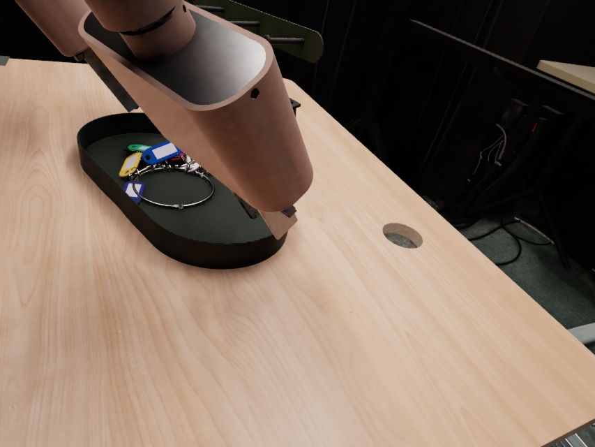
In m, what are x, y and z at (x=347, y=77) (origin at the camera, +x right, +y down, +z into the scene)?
(0.235, -0.679, 2.000)

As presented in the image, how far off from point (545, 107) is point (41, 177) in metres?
1.607

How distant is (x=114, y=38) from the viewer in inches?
9.72

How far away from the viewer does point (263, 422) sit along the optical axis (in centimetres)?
28.9

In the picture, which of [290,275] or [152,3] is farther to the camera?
[290,275]

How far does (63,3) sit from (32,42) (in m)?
1.469

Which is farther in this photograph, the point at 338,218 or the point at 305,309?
the point at 338,218

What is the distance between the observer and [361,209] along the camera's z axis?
54.1 centimetres

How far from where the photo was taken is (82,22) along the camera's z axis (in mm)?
266

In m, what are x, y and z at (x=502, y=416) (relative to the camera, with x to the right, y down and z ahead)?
(0.159, 0.149, 0.328)

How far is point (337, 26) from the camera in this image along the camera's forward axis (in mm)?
1801

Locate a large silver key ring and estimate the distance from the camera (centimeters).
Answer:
(130,163), 50.2 centimeters

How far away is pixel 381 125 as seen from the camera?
6.779 ft

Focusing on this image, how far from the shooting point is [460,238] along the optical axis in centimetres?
53.0

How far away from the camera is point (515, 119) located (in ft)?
4.923

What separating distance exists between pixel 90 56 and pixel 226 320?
339mm

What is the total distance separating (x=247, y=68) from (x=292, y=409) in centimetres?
22.6

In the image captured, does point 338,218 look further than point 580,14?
No
